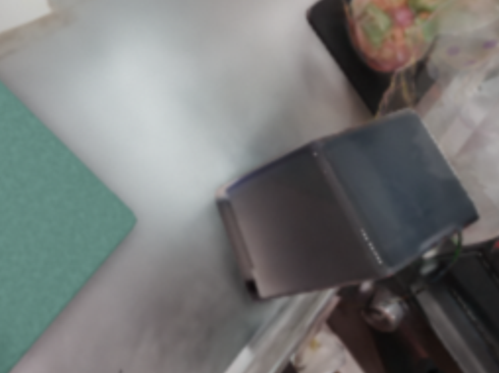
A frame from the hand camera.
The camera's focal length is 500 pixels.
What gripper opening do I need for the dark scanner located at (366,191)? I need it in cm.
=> 9.8 cm
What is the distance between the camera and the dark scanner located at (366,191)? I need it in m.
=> 0.334 m
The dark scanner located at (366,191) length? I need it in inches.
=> 7.3 in
